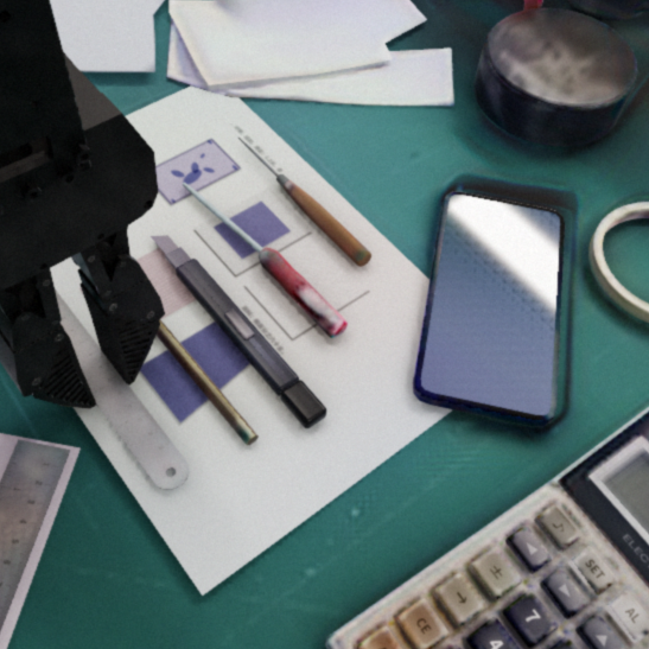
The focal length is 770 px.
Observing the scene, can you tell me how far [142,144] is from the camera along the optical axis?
10.95 inches

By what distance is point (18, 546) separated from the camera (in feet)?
1.191

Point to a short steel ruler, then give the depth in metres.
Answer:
[127,425], 0.398 metres

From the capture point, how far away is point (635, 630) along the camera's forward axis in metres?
0.340

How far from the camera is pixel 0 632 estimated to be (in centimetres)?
34.4

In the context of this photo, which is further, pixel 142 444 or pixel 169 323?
pixel 169 323

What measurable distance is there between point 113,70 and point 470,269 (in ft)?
0.950

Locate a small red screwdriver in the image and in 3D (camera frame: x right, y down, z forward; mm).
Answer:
(286, 272), at (-22, -30, 449)

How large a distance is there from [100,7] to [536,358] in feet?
1.370

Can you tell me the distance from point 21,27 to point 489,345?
30.8 centimetres

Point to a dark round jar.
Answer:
[548, 129]

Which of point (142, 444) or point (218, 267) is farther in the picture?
point (218, 267)

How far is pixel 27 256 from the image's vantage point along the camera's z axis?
279mm

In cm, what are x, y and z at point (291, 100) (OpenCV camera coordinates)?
(-2.4, -15.9, 54.9)

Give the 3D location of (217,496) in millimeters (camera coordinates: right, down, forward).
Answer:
(-53, 86, 384)

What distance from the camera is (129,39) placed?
56.5 centimetres

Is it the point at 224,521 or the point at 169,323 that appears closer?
the point at 224,521

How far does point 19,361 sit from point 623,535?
287 millimetres

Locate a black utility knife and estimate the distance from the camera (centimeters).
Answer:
[221, 310], 43.6 centimeters

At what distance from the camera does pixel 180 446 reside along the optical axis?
39.7 cm

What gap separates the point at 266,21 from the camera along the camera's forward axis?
59.1cm
